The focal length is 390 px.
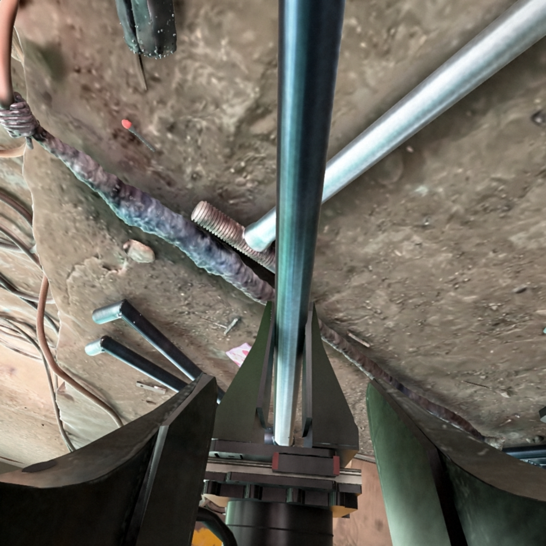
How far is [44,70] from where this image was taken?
0.276 m

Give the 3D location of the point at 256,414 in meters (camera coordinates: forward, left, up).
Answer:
(0.196, 0.008, -0.071)

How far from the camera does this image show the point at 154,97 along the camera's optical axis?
0.876ft

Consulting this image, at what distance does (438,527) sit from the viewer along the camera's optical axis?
7.6 centimetres

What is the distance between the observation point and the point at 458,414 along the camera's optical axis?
0.544m

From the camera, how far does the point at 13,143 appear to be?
0.555 m

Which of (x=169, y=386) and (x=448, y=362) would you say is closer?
(x=448, y=362)

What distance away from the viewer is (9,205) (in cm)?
63.6

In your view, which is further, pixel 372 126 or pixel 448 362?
pixel 448 362

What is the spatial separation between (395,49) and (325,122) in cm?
12.9

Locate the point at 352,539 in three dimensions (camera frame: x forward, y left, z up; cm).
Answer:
(66.3, -13.5, -45.4)

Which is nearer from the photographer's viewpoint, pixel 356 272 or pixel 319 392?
pixel 319 392

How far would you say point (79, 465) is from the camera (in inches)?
2.76

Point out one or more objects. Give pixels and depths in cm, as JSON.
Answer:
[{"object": "rough rod", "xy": [119, 200], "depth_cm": 30.4}, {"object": "dark steel pipe", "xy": [297, 114], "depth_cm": 12.4}, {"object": "t-shaped metal rod", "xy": [530, 16], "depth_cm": 17.9}, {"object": "cable", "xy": [41, 323], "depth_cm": 63.6}, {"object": "electrode holder", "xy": [137, 17], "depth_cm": 19.9}]

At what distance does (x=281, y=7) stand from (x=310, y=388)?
0.161 metres

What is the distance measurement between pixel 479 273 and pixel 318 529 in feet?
0.826

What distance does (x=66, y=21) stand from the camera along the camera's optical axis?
0.250 metres

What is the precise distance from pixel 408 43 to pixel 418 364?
370mm
